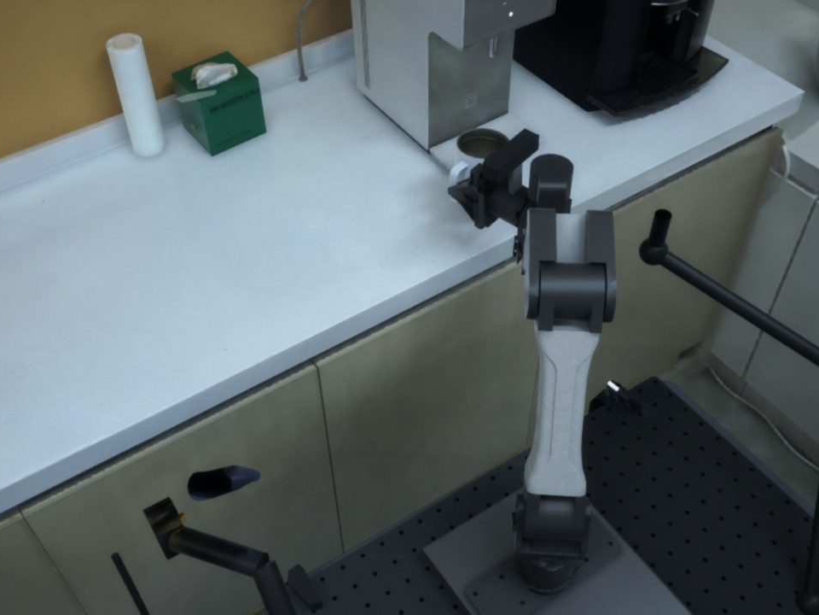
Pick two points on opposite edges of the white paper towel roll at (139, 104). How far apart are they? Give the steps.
True size ≈ 22.0 cm
Endpoints: (121, 34), (152, 156)
Apparent size = √((152 − 121)² + (156 − 34)²) = 126 px
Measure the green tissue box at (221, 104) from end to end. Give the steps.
True size ≈ 16.0 cm
Endpoints: (203, 60), (238, 145)
Apparent size = √((238 − 203)² + (145 − 60)²) = 92 px
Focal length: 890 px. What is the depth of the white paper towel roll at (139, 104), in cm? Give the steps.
Depth = focal length × true size ÷ apparent size = 890 × 22.0 ÷ 126 = 155.4 cm
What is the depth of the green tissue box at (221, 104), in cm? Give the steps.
Depth = focal length × true size ÷ apparent size = 890 × 16.0 ÷ 92 = 154.8 cm
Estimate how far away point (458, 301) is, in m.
1.484
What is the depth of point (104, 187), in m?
1.561
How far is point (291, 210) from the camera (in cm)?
149.7
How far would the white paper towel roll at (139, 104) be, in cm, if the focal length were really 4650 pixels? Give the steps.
Depth = focal length × true size ÷ apparent size = 4650 × 22.0 ÷ 126 = 811.9 cm
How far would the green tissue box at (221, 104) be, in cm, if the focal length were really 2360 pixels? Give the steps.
Depth = focal length × true size ÷ apparent size = 2360 × 16.0 ÷ 92 = 410.4 cm
